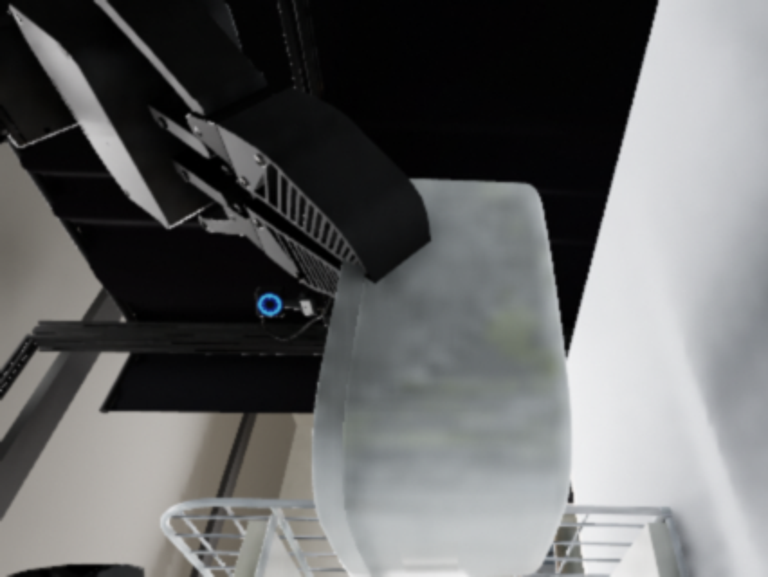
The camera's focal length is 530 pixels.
Query: How far left or right of the fingertips is point (x=374, y=561)?
Result: 2.6 cm left
Query: Say the move that gets the fingers lined up with the white food container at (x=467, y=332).
Result: 0.1 cm right; 2.9 cm up
Query: Estimate the gripper-frame move that brings the fingertips to point (x=365, y=336).
Result: 2.5 cm left; 2.8 cm up; 4.5 cm forward
Query: Where do I need to move, side to side and up and down, to be pointing at point (x=397, y=547)?
Result: 1.8 cm left; 3.0 cm down
